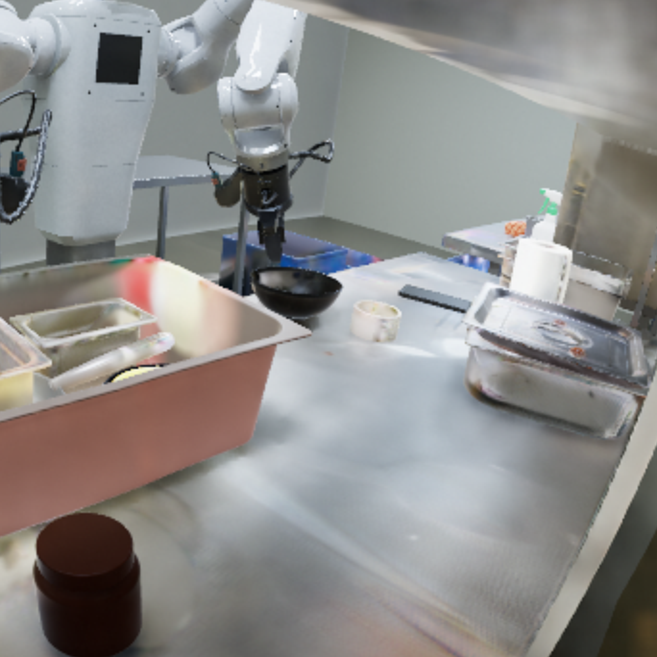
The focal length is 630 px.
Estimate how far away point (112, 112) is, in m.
0.93
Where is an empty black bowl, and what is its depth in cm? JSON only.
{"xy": [296, 287], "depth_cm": 123.0}
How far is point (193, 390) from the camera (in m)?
0.63
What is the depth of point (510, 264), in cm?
140.0
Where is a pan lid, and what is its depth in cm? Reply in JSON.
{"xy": [533, 331], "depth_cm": 97.4}
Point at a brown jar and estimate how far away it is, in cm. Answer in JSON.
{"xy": [108, 579], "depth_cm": 41.6}
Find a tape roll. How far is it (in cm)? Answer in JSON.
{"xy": [375, 329], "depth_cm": 110.3}
